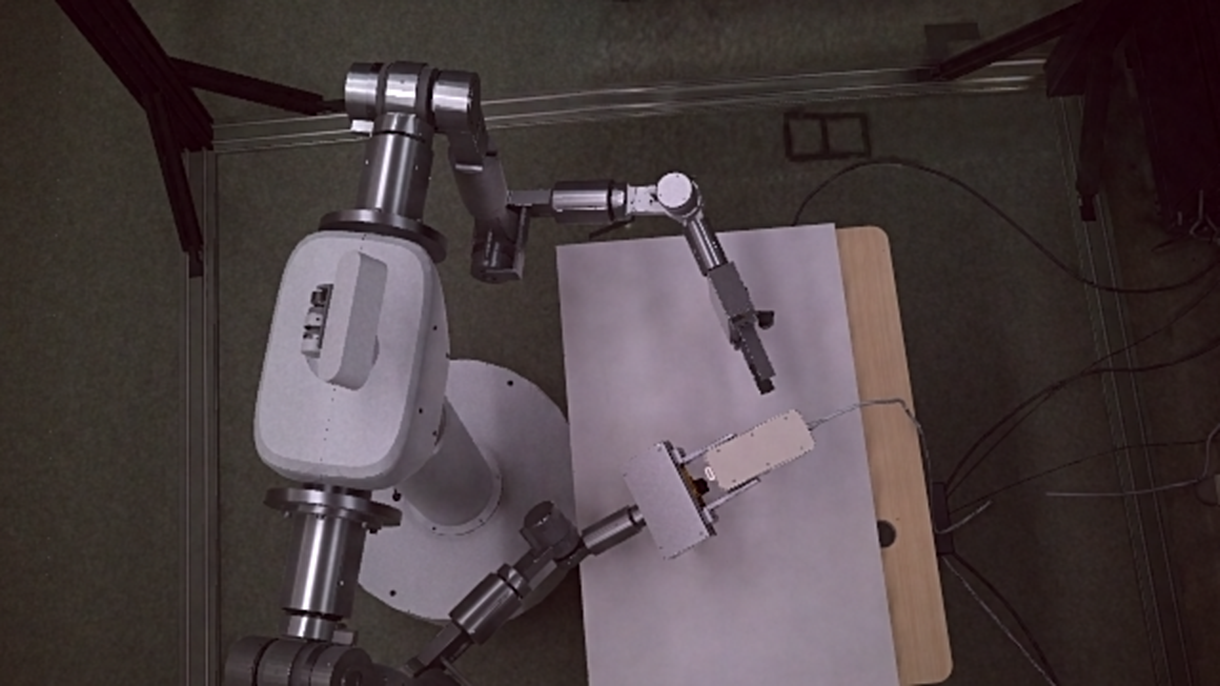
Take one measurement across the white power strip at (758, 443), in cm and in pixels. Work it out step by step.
True size: about 7.1 cm
Edges: (751, 428), (772, 470)
Size in pixels = sqrt((772 - 751)^2 + (470 - 428)^2) = 47 px
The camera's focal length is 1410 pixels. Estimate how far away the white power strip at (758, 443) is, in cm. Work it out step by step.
Distance = focal length * true size / size in pixels = 1410 * 7.1 / 47 = 213.0 cm
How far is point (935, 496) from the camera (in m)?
2.951
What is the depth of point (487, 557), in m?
2.690
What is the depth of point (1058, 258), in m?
3.116
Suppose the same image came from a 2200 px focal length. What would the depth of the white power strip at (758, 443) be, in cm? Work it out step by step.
Distance = focal length * true size / size in pixels = 2200 * 7.1 / 47 = 332.3 cm
